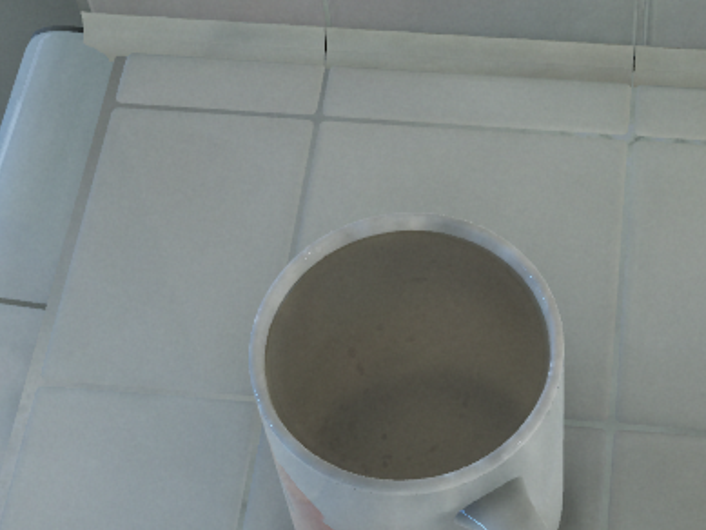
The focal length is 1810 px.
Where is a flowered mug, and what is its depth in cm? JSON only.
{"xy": [434, 372], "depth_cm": 47.5}
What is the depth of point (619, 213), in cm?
61.6
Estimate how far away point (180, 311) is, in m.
0.598
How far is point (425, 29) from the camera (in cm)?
64.7
